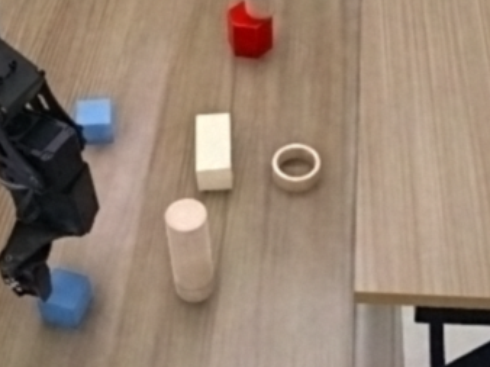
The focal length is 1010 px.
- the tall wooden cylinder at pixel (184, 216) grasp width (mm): 29
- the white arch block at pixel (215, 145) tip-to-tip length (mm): 66
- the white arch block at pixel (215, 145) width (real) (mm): 30
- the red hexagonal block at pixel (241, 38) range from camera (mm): 931
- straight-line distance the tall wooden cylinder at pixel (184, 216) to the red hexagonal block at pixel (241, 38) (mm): 266
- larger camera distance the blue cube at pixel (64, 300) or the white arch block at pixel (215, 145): white arch block
